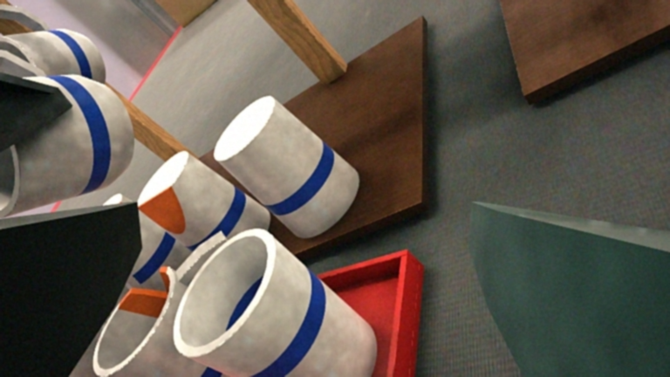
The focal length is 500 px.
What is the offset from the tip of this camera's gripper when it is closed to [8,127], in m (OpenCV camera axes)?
(-0.102, -0.029, 0.064)

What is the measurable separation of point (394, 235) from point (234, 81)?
1.448 ft

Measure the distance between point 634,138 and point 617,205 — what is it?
0.104 ft

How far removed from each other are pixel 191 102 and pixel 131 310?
0.50 meters

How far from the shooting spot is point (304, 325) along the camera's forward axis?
0.573 feet

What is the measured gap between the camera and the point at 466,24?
1.093ft

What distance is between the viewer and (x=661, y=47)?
0.695 feet

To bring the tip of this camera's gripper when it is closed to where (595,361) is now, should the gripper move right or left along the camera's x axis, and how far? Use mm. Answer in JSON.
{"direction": "right", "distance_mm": 38}

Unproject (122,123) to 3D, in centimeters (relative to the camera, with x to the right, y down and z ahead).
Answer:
(-9.8, -3.0, 23.0)

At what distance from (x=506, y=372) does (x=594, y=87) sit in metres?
0.13

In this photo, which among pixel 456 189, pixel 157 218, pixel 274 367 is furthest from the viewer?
pixel 157 218

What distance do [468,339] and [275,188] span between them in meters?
0.12

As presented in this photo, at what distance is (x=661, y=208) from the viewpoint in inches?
6.64

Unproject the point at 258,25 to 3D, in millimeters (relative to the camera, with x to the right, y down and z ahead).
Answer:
(-112, -240, 735)

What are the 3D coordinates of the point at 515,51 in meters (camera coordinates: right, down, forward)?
(0.095, -0.072, 0.262)

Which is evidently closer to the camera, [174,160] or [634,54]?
[634,54]

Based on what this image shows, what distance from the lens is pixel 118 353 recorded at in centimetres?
24.7

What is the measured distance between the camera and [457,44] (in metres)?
0.32

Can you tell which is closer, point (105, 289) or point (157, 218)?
point (105, 289)

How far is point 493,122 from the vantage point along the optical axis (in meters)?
0.25

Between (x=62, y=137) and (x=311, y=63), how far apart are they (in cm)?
22.1

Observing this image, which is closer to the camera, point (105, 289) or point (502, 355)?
point (105, 289)

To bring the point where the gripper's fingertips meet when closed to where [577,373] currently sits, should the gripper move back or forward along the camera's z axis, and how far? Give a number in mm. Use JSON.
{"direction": "back", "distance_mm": 38}

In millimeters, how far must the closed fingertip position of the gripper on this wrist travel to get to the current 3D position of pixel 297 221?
169

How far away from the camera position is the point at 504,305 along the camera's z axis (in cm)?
8.4

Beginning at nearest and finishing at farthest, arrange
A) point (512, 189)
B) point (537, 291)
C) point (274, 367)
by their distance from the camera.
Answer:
point (537, 291), point (274, 367), point (512, 189)

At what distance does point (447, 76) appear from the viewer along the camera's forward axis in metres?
0.31
